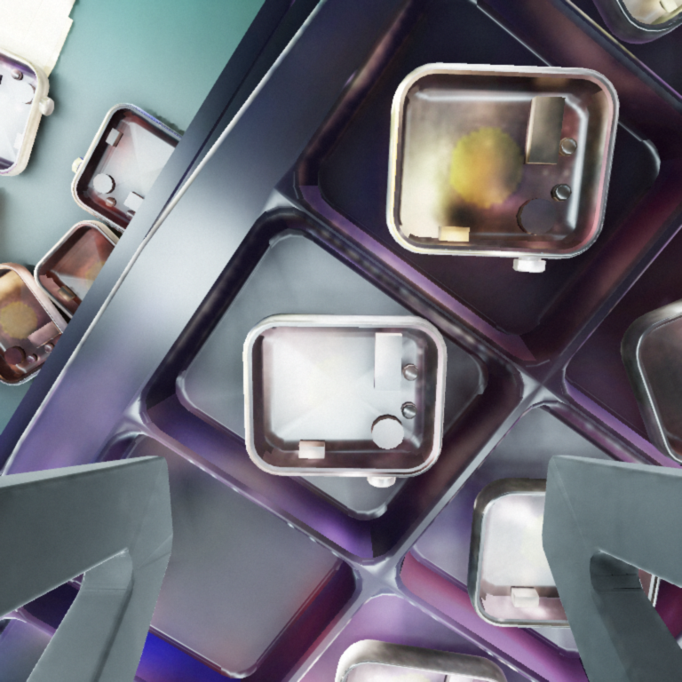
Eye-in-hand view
Q1. The point at (96, 168) vs the point at (445, 101): how much deeper into the scene is the first?
A1. Roughly 0.104 metres.

Q2. I'd like the distance from the camera to the point at (204, 512).
A2. Roughly 0.140 metres.

Q3. Please report the distance between the lens and the point at (501, 363).
A3. Roughly 0.120 metres.

